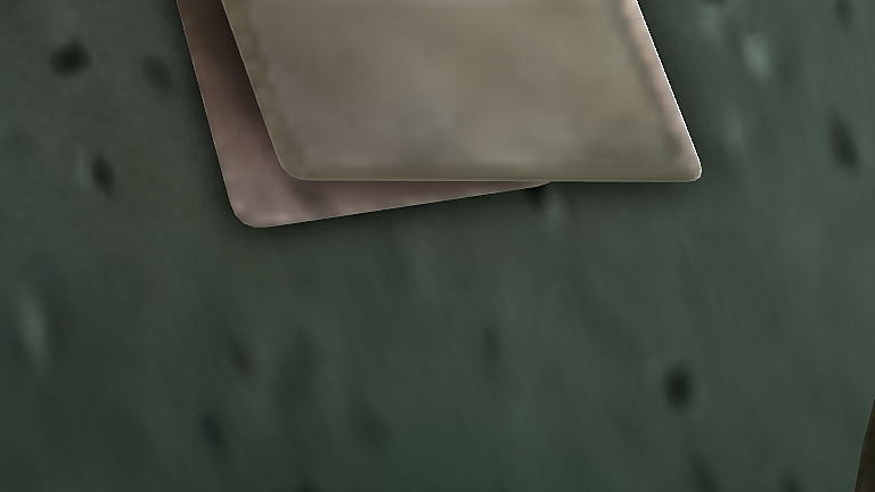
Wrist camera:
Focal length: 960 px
The side of the gripper that the point at 528,117 is on is the right.
In the pointing direction, the distance still to close between the jaws and the point at 451,49 is 13.9 centimeters.
Measured from the fingertips, the point at 284,185 is 15.1 centimeters away.
The depth at the point at 528,117 is 20.5 centimeters.
